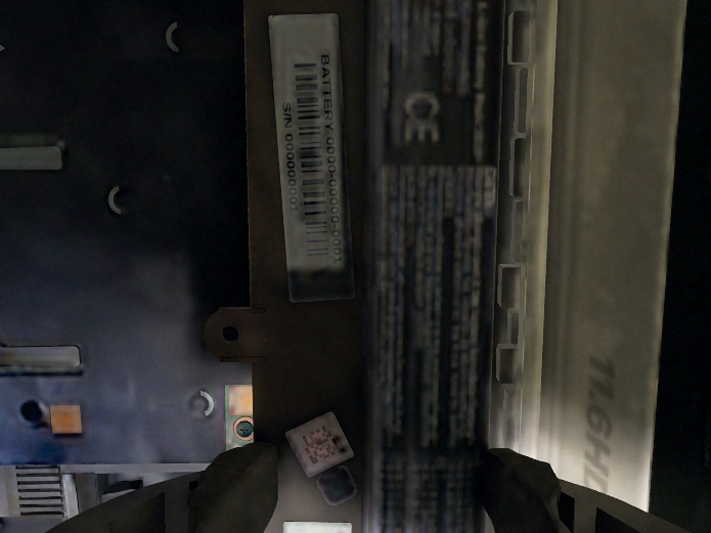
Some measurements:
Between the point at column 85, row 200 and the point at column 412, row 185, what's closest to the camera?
the point at column 412, row 185
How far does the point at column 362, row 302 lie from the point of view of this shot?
approx. 107 millimetres
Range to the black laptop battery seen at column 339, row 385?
approx. 110 millimetres
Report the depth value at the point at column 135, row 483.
approx. 155 millimetres
